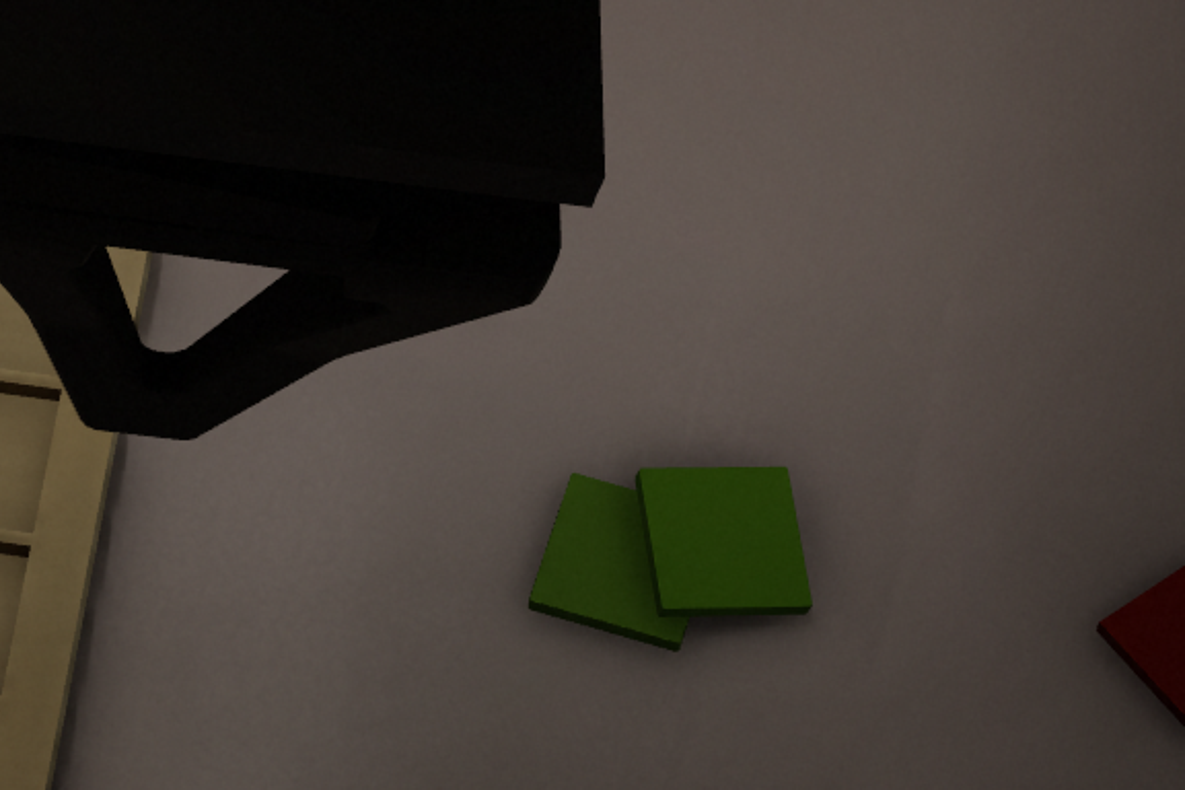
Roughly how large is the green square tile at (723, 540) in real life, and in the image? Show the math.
Physical size ≈ 2.5 cm
Endpoints: (646, 542), (799, 539)
Apparent size = √((799 − 646)² + (542 − 539)²) = 153 px
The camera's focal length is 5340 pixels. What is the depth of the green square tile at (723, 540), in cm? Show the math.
Distance from the camera = focal length × physical size ÷ apparent size = 5340 × 2.5 ÷ 153 = 87.3 cm
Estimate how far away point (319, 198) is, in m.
0.576
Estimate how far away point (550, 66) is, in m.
0.564
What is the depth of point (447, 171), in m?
0.557
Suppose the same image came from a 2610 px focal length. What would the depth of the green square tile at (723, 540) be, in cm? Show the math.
Distance from the camera = focal length × physical size ÷ apparent size = 2610 × 2.5 ÷ 153 = 42.6 cm
